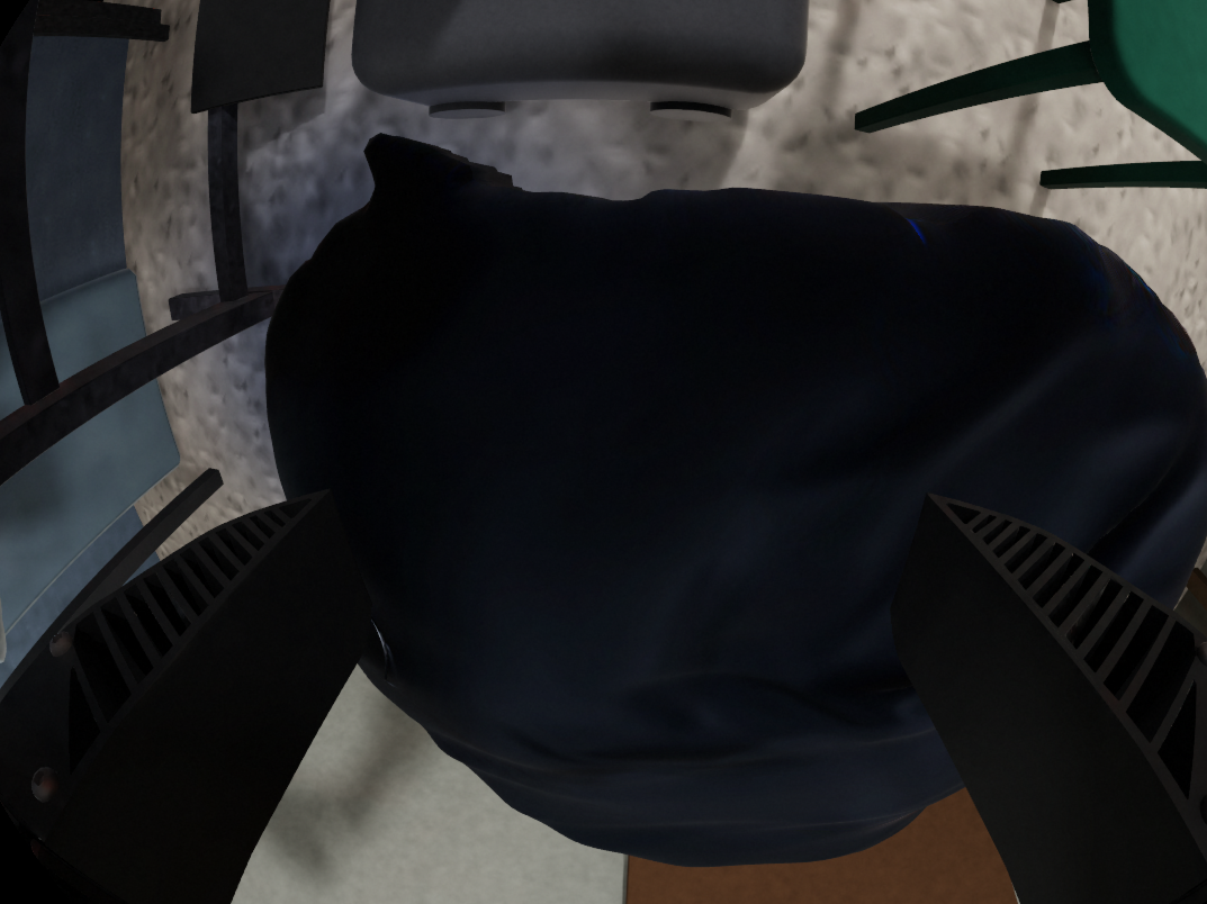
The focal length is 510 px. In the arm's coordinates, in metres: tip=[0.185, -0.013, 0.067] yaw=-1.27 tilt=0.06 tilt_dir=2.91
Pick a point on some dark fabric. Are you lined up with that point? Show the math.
Dark fabric: at (394, 165)
Spot straight below the gripper: (637, 424)
Gap right in the picture ≈ -0.101 m
Gap up in the picture ≈ 0.067 m
Picture right, in the arm's axes = (cos(yaw), sin(yaw)) = (cos(-1.27), sin(-1.27)) = (0.296, -0.955)
Picture up, in the arm's axes = (-sin(yaw), cos(yaw)) = (0.955, 0.296)
Move = gap right × picture right + gap up × picture up = -0.101 × (0.296, -0.955) + 0.067 × (0.955, 0.296) = (0.034, 0.116) m
Goal = tip + move = (0.185, -0.013) + (0.034, 0.116) = (0.219, 0.103) m
Length of the move = √(0.034² + 0.116²) = 0.121 m
Lined up (within 0.02 m)? 0.121 ≥ 0.02, so no
